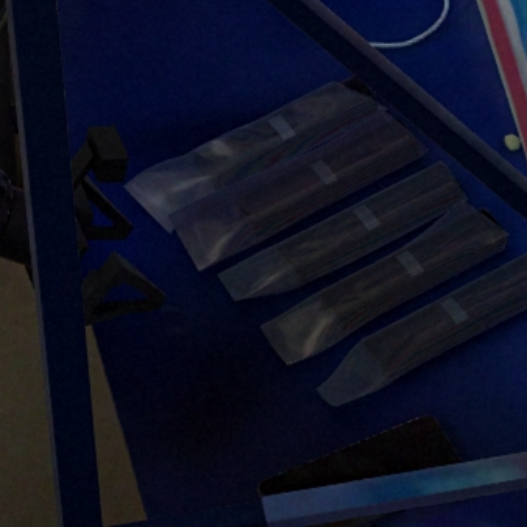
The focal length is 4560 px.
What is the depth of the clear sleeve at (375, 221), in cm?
403.7
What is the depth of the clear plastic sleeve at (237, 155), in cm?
408.1
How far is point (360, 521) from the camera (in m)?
3.694
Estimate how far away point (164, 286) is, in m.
3.867
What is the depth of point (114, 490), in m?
4.649
